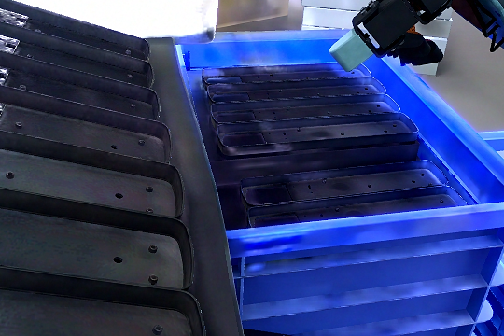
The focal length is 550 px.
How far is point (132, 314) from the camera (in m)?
0.344
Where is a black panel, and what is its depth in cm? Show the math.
Location: (383, 178)
Endpoints: (239, 195), (440, 169)
Size in pixels = √((440 - 239)² + (195 - 169)²) = 203 px
Real size ≈ 35.0 cm
Depth = focal length · real size / size in pixels = 550 · 35.0 / 203 = 94.8 cm
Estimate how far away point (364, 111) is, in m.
1.026
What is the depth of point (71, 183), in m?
0.431
